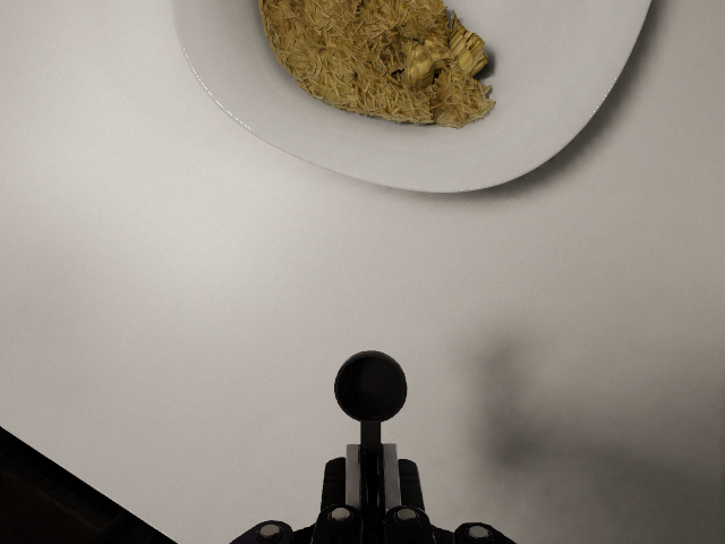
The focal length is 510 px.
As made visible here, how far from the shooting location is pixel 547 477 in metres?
0.30

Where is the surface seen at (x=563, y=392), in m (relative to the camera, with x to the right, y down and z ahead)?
(0.114, 0.068, 0.289)

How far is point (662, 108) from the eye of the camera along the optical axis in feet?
0.86

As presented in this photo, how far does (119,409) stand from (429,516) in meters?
0.20

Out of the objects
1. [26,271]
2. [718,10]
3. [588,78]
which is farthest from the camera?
[26,271]

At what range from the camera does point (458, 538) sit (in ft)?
0.43

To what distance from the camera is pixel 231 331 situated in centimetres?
29.7

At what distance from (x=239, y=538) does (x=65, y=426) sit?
0.24 meters

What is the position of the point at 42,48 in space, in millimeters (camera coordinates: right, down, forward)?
(-176, -123, 280)

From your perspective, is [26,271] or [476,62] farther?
[26,271]

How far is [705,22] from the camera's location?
0.840 ft

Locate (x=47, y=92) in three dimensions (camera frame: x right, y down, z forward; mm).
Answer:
(-175, -100, 284)

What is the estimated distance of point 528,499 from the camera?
0.983ft

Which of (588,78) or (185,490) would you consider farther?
(185,490)

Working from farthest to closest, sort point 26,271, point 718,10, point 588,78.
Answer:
point 26,271 → point 718,10 → point 588,78

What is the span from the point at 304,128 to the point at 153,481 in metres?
0.23

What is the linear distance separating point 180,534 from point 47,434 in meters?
0.10

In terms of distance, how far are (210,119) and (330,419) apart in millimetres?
184

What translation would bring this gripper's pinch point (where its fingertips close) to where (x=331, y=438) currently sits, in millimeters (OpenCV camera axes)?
(-21, 28, 120)

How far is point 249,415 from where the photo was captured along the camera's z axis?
304mm

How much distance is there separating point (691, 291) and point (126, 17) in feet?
1.11

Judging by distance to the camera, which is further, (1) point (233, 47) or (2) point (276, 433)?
(2) point (276, 433)

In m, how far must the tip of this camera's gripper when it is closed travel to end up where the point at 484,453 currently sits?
0.14

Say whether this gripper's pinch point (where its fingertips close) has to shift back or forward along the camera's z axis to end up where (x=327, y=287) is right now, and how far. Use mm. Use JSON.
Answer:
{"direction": "forward", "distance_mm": 107}

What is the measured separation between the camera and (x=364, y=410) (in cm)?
17.7

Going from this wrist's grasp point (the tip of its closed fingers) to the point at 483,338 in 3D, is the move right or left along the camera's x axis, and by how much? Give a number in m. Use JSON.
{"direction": "right", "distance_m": 0.065}

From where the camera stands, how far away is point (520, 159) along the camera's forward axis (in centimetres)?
23.3
